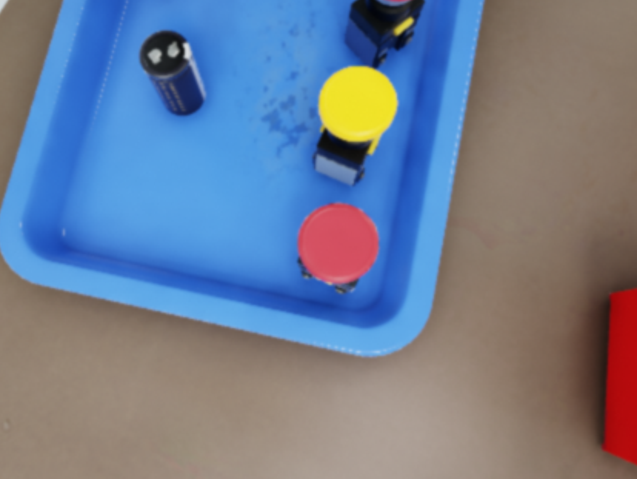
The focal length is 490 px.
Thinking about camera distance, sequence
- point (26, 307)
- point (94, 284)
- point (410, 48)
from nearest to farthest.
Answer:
point (94, 284)
point (26, 307)
point (410, 48)

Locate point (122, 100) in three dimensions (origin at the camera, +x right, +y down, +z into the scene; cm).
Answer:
(-13.7, -9.6, 32.9)

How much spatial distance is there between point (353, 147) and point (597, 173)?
172 mm

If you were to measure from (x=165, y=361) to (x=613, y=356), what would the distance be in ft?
0.90

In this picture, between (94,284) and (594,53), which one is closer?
(94,284)

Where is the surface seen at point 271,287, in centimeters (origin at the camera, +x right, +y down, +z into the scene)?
(-3.2, 3.1, 31.0)

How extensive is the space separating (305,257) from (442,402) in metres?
0.14

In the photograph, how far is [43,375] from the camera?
29.6 centimetres

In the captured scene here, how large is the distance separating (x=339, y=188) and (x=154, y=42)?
5.66 inches

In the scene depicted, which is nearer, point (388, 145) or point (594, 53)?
point (388, 145)

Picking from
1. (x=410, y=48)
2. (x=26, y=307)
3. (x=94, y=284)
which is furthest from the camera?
(x=410, y=48)

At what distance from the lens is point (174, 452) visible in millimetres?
293

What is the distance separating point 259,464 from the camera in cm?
29.4

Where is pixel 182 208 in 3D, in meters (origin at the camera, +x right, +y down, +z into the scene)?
(-0.092, -0.020, 0.318)

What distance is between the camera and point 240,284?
30.9 cm

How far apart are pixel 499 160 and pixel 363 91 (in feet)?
0.42

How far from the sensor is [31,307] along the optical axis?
30.3 cm

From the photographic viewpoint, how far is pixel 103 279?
0.905ft

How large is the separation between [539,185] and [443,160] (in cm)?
8.0

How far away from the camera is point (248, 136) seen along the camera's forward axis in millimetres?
330

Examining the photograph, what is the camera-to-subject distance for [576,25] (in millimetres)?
362

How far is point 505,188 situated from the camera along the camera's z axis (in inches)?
13.28

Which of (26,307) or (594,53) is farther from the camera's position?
(594,53)
